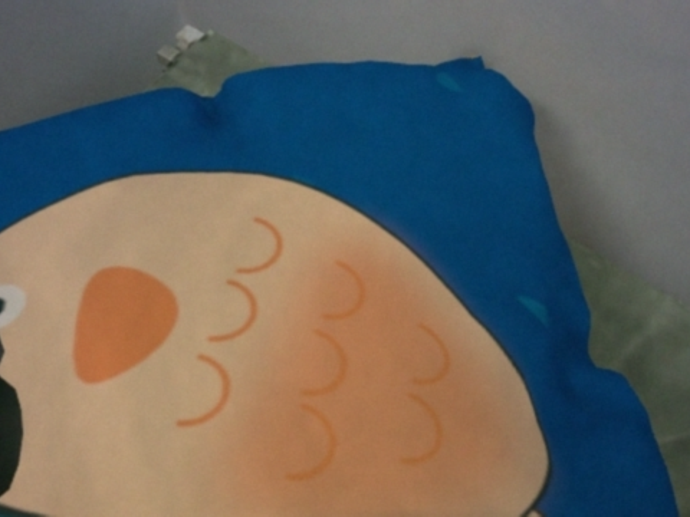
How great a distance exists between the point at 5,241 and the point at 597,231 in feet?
1.074

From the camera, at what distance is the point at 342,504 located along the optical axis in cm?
29.7

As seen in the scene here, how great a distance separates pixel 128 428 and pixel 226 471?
0.113 ft

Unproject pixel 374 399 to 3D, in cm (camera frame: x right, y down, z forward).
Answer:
(1.0, 4.8, 32.4)

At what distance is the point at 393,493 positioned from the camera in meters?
0.304

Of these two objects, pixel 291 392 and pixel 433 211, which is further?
pixel 433 211

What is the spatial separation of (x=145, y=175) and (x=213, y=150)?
3.2 cm

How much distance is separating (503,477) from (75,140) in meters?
0.217

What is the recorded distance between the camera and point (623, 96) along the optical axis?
1.523 feet

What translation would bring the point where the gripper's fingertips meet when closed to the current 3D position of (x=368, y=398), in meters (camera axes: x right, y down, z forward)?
(0.000, 0.038, 0.234)

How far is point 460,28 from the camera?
0.505 metres

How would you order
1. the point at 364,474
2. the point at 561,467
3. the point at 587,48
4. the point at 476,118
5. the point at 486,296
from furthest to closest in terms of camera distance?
the point at 587,48
the point at 476,118
the point at 486,296
the point at 561,467
the point at 364,474

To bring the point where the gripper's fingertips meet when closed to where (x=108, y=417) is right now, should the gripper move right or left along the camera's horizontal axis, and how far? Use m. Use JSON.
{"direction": "left", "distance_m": 0.083}

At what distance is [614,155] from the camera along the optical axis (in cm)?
49.5

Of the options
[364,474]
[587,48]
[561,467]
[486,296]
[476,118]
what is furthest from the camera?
[587,48]

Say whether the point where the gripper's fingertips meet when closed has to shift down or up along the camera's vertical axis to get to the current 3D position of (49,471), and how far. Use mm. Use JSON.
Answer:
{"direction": "down", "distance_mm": 55}

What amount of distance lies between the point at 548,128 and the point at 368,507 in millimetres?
279

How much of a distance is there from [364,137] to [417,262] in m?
0.061

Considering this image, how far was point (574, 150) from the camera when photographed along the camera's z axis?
511 mm

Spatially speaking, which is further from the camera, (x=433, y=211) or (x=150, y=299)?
(x=433, y=211)

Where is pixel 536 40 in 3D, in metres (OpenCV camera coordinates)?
(0.096, -0.109, 0.477)

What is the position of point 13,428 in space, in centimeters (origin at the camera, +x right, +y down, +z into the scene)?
(-3.1, 1.6, 9.0)

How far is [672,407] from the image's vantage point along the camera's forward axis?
0.505 m

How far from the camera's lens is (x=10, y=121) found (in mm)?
583

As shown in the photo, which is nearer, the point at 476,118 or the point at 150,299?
the point at 150,299

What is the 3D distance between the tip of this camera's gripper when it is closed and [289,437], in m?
0.224

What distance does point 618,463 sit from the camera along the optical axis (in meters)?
0.337
